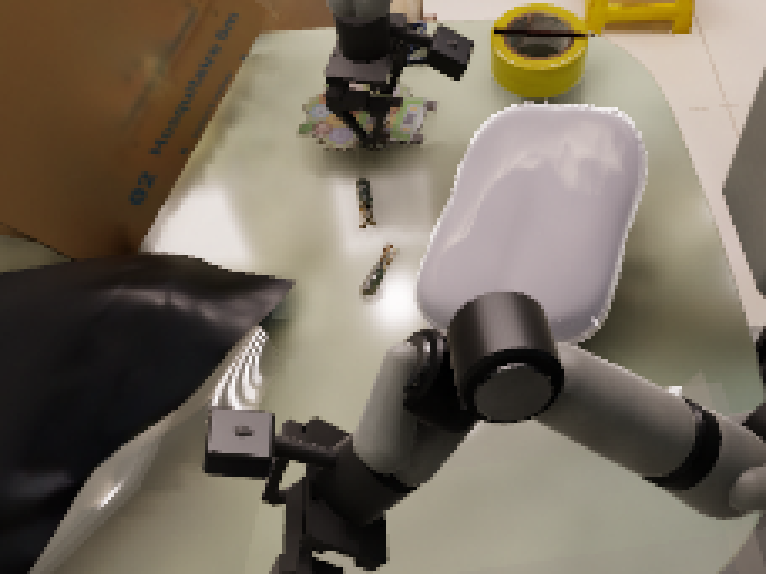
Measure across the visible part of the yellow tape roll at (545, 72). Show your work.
True span ≈ 11.4 cm
Opposite edges: (490, 50), (587, 50)
Span in the image = 587 − 490 = 97 px
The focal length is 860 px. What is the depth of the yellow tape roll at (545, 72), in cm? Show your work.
Distance from the camera = focal length × true span / span in the image = 860 × 11.4 / 97 = 101.1 cm
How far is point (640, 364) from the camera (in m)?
0.86
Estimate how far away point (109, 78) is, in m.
0.95
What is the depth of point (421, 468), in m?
0.56
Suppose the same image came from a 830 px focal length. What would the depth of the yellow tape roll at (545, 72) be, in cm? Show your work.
Distance from the camera = focal length × true span / span in the image = 830 × 11.4 / 97 = 97.5 cm
